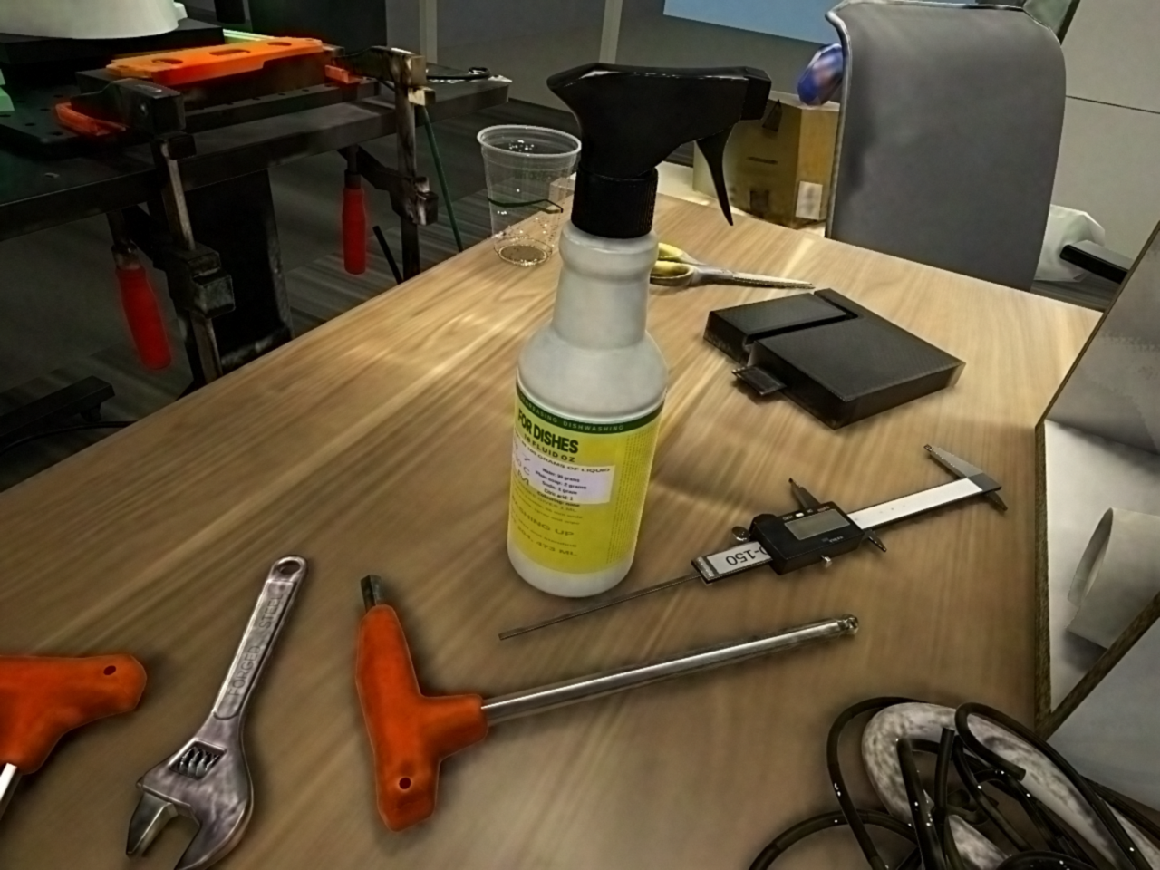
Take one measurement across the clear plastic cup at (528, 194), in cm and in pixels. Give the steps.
Actual size ≈ 13.2 cm
Edge pixels: (528, 126), (528, 266)
Size in the image = 266 - 126 = 140 px
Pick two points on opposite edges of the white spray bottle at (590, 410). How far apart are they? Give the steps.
Actual size ≈ 6.6 cm
Edge pixels: (514, 402), (661, 418)
Size in the image = √((661 - 514)² + (418 - 402)²) = 148 px
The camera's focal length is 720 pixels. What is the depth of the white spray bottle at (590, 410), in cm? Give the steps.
Depth = focal length · actual size / size in the image = 720 · 6.6 / 148 = 32.1 cm
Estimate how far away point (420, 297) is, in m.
0.618
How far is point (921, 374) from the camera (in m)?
0.555
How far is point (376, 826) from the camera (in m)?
0.272
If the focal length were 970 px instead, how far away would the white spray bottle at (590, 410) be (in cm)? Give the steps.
Depth = focal length · actual size / size in the image = 970 · 6.6 / 148 = 43.3 cm
